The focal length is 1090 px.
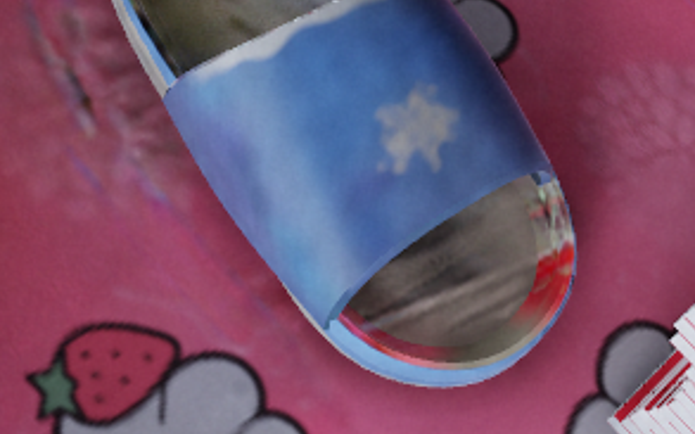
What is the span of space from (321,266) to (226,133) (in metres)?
0.040

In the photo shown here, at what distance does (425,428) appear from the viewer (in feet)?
0.925

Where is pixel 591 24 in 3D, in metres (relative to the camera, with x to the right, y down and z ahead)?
(0.078, -0.061, 0.339)

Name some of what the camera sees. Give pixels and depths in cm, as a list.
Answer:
- blue slipper (404, 183): 26.0 cm

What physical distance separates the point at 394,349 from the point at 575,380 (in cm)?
5.5

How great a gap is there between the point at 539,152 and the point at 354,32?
0.060 m

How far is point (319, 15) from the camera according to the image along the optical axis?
0.256 m

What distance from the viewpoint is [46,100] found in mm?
302

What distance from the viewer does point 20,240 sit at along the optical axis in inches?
11.25

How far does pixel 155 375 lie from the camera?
0.277m

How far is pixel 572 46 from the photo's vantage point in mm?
335

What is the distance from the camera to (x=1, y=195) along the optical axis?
0.290 meters

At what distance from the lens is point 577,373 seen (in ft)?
0.963

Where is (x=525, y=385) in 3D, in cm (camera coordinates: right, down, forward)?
(4.7, 4.4, 29.0)
